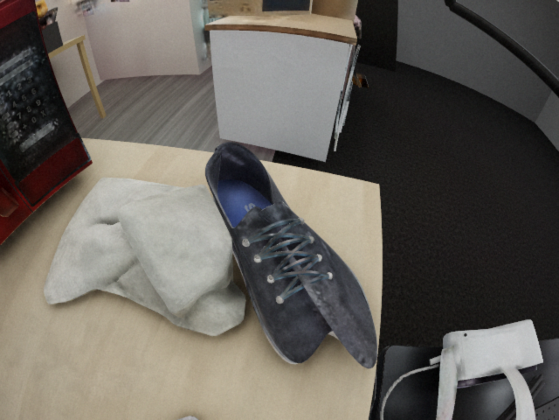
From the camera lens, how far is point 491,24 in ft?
0.698

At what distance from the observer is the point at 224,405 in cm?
14.9

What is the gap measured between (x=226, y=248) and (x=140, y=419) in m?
0.169

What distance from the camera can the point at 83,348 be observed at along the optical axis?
157mm

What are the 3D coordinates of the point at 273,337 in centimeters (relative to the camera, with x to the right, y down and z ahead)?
(-0.4, 9.1, 16.2)

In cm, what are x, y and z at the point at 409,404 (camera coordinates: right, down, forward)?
(17.4, 26.1, 23.0)

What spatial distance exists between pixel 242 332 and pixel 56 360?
0.201m

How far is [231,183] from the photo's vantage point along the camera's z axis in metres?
0.266

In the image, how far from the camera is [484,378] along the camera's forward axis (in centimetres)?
17.3

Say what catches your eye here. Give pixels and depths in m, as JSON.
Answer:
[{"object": "dark grey sneaker", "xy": [329, 295], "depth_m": 0.163}, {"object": "white cloth", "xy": [155, 221], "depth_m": 0.150}]

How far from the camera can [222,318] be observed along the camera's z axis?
0.580 ft

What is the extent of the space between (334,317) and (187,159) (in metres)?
0.273

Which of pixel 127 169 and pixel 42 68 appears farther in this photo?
pixel 127 169

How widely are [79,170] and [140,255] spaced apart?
0.737 ft

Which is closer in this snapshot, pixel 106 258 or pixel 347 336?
pixel 347 336

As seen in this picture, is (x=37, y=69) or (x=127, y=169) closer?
(x=37, y=69)

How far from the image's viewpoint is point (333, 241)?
251 mm

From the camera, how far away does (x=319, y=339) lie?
162 millimetres
